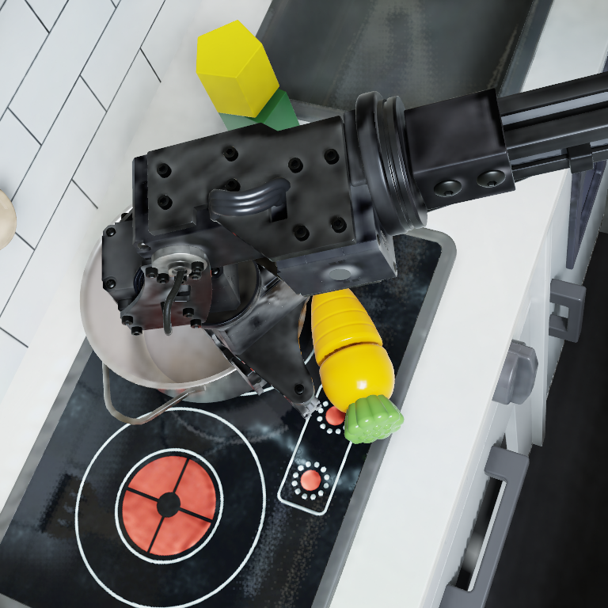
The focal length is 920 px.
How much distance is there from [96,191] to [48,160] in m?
0.06

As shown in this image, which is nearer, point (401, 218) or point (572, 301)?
point (401, 218)

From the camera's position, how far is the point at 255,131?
0.30 metres

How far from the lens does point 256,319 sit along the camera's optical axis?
398 mm

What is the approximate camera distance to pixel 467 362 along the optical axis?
49.3 centimetres

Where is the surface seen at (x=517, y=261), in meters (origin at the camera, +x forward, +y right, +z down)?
(0.510, 0.118, -0.024)

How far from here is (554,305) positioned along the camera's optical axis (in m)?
0.80

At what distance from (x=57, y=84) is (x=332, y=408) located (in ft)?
0.79

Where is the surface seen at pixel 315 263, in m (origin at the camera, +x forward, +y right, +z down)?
(0.284, 0.004, -0.013)

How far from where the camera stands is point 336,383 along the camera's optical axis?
1.523ft

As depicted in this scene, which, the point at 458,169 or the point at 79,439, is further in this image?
the point at 79,439

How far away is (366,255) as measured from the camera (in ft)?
0.93

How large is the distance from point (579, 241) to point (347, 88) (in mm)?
262

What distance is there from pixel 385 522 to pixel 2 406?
24.0 centimetres

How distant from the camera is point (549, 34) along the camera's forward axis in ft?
1.84

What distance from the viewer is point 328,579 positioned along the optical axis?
0.46 m

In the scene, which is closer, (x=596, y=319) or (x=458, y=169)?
(x=458, y=169)

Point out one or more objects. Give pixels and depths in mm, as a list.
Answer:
- yellow block (238,60): 509 mm
